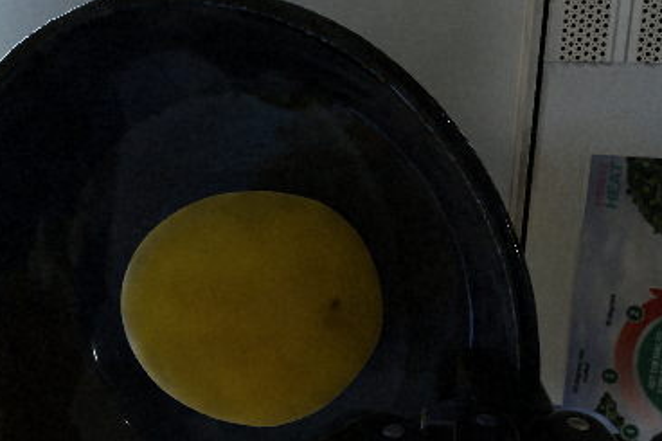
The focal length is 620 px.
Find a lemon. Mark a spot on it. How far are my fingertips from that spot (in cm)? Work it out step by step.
Where the fingertips would meet: pixel (490, 382), depth ≈ 16.8 cm
Lemon: pixel (283, 339), depth ≈ 15.3 cm
Forward = object depth − fingertip depth = 15.3 − 16.8 = -1.5 cm
Right of the fingertips ≈ -5.4 cm
Down from the fingertips ≈ -1.4 cm
Total distance = √(forward² + right² + down²) = √((-1.5)² + (-5.4)² + (-1.4)²) = 5.8 cm
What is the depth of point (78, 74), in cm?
18.2
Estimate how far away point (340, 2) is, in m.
0.236
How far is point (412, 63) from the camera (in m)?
0.230
